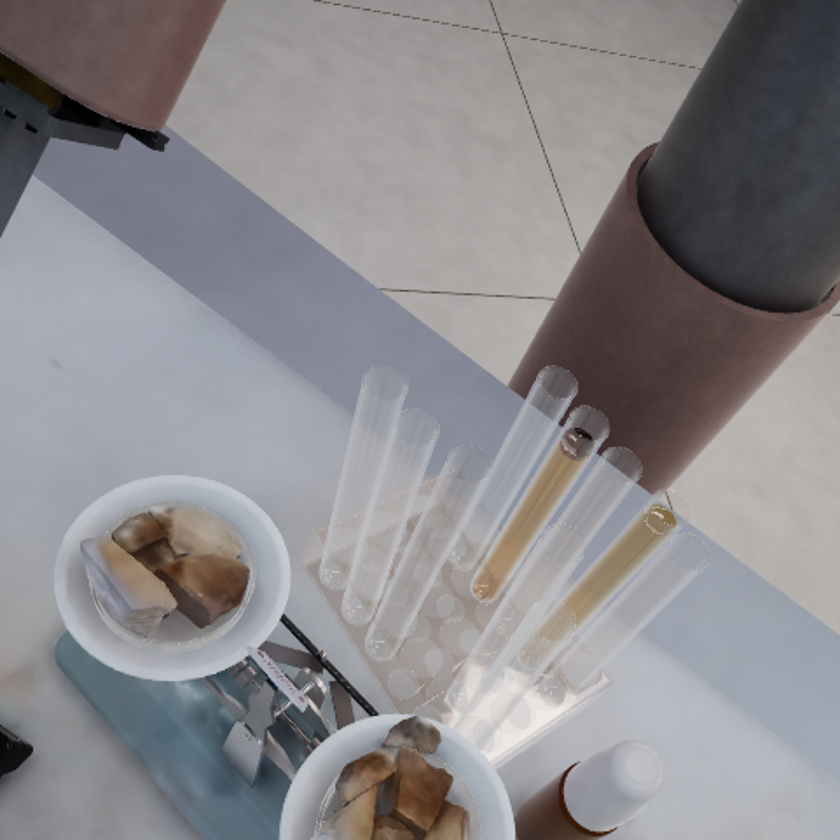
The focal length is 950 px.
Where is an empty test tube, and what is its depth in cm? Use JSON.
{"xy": [402, 601], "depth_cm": 41.1}
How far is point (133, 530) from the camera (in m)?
0.349
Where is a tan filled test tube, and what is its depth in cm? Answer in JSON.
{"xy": [523, 526], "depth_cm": 42.8}
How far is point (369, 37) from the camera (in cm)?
200.6
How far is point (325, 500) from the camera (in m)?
0.505
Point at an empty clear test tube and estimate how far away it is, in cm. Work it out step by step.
Pixel: (512, 664)
Opposite edges: (497, 657), (532, 684)
Span in pixels = sqrt((532 - 497)^2 + (684 - 657)^2) = 44 px
Real span: about 1.6 cm
Distance from the camera = focal length * real span / span in pixels = 950 * 1.6 / 44 = 34.5 cm
